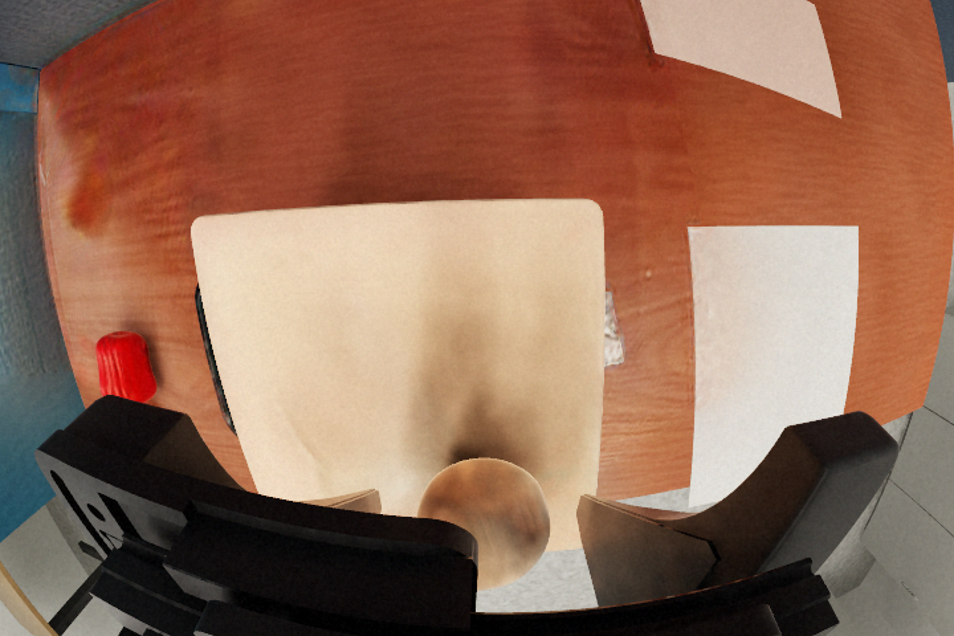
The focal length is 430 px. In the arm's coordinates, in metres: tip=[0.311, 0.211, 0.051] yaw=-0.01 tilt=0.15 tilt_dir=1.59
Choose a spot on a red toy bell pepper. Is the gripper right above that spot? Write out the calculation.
Red toy bell pepper: pixel (118, 351)
Where the gripper would land: (480, 476)
Offset right in the image ≈ -0.257 m
Offset up in the image ≈ 0.006 m
Image right, in the arm's axes = (cos(yaw), sin(yaw)) = (cos(-0.01), sin(-0.01)) = (1.000, -0.010)
Image up, in the arm's axes = (-sin(yaw), cos(yaw)) = (0.010, 1.000)
Move = offset right · image right + offset up · image up = -0.257 · (1.000, -0.010) + 0.006 · (0.010, 1.000) = (-0.257, 0.009) m
Goal = tip + move = (0.311, 0.211) + (-0.257, 0.009) = (0.054, 0.220) m
Length of the move = √((-0.257)² + 0.009²) = 0.257 m
Lined up (within 0.02 m)? 0.257 ≥ 0.02, so no
